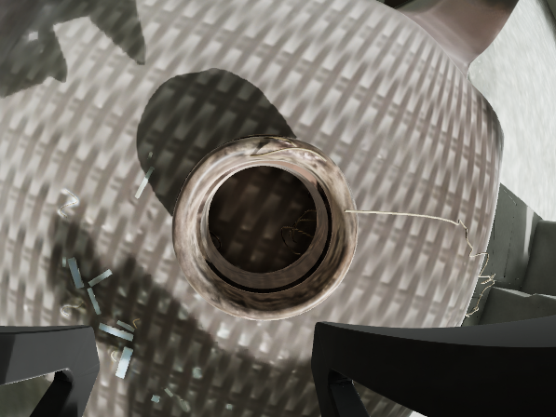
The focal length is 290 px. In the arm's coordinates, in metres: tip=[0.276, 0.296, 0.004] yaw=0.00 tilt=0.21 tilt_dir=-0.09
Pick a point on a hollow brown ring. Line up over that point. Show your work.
Hollow brown ring: at (214, 271)
Going straight down, the gripper lands at: (185, 269)
Offset right in the picture ≈ 0.017 m
Offset up in the picture ≈ -0.006 m
Picture right, in the arm's axes = (cos(yaw), sin(yaw)) = (cos(0.00), sin(0.00)) = (1.000, 0.000)
Picture up, in the arm's axes = (-sin(yaw), cos(yaw)) = (0.000, 1.000)
Move = offset right · picture right + offset up · picture up = 0.017 · (1.000, 0.000) + (-0.006) · (0.000, 1.000) = (0.017, -0.006) m
Goal = tip + move = (0.276, 0.296) + (0.017, -0.006) = (0.293, 0.290) m
Length of the move = √(0.017² + (-0.006)²) = 0.018 m
Lined up to begin with (within 0.02 m)? 0.018 < 0.02, so yes
